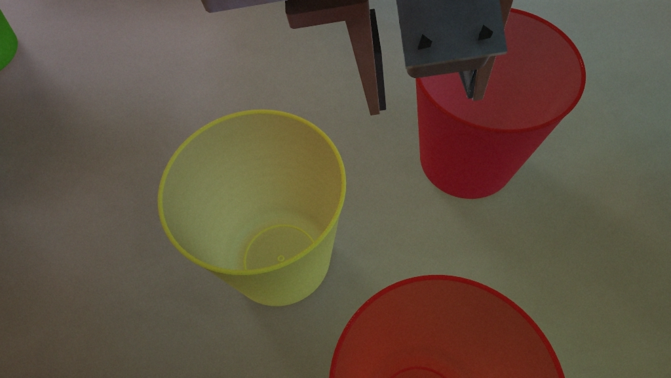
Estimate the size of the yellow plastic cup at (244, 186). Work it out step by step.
Actual span ≈ 7.7 cm
Endpoints: (179, 145), (333, 244)
Span in pixels = √((333 − 179)² + (244 − 145)²) = 183 px
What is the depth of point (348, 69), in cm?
33.2
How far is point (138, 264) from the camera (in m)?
0.269
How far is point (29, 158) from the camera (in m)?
0.308
